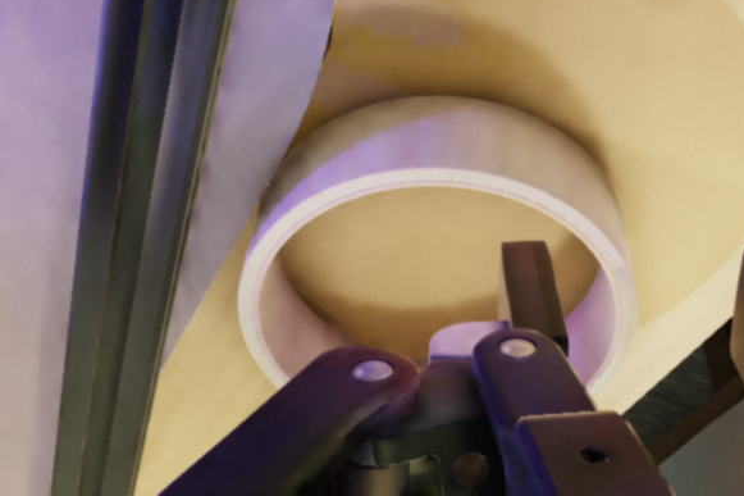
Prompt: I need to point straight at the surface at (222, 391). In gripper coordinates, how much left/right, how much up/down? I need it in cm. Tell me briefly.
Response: Move 9.5 cm to the left and 6.3 cm down.

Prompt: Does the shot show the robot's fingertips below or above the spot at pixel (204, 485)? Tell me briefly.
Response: The robot's fingertips appear above the spot at pixel (204, 485) in the shot.

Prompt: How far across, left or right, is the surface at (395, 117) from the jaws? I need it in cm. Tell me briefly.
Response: 4.4 cm to the left or so.

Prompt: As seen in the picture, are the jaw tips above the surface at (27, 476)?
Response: Yes.

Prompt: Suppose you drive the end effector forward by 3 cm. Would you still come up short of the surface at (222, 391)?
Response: Yes.

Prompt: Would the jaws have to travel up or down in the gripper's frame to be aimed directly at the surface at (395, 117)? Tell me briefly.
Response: Move the gripper up.

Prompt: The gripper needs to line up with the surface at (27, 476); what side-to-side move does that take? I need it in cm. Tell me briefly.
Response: 15.7 cm to the left, more or less.

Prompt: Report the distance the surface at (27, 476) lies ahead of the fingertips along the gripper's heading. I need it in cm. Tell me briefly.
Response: That'd be 7.8 cm.

